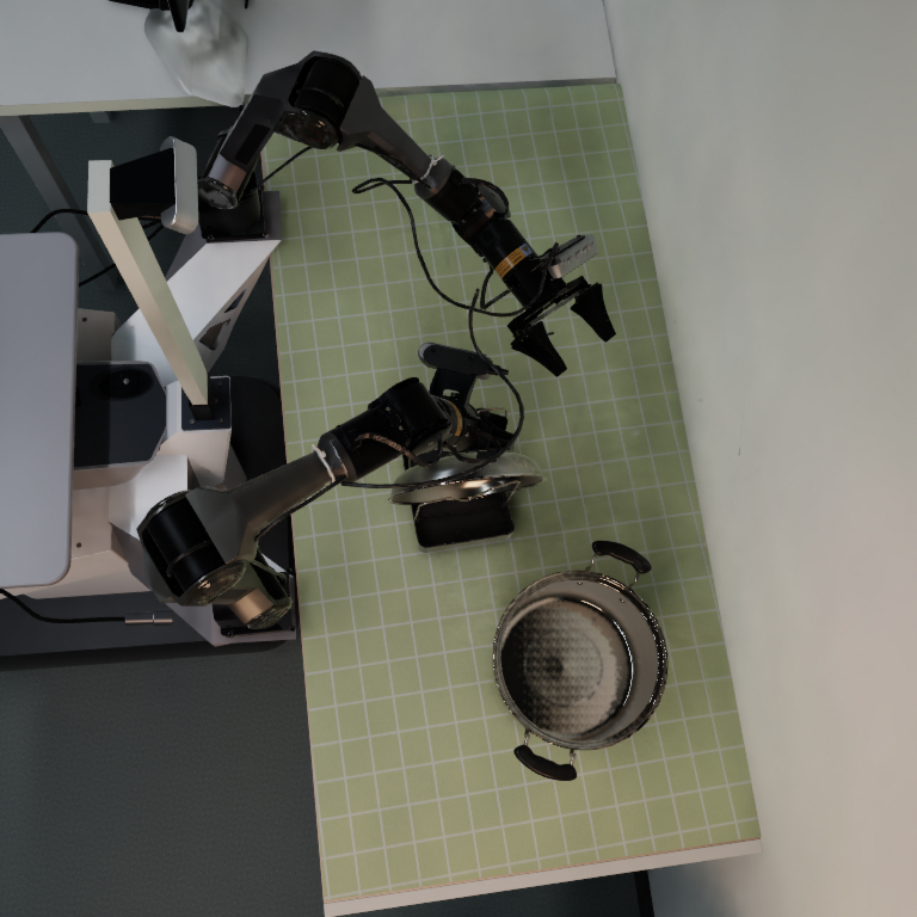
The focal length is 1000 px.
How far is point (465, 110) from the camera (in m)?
1.642
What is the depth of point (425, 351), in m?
1.135
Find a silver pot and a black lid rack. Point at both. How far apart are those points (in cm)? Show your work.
Silver pot: at (555, 646), depth ≈ 139.9 cm
Black lid rack: at (438, 521), depth ≈ 143.7 cm
Gap across the image ≈ 23.9 cm
Depth gap = 143.7 − 139.9 = 3.8 cm
Distance = √(gap across the image² + depth gap²) = √(23.9² + 3.8²) = 24.2 cm
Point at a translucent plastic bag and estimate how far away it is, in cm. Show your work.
Pixel: (199, 63)
Edges: (156, 53), (248, 53)
Apparent size = 248 − 156 = 92 px
Real size ≈ 14.8 cm
Distance = focal length × real size ÷ apparent size = 1000 × 14.8 ÷ 92 = 160.9 cm
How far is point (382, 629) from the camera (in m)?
1.390
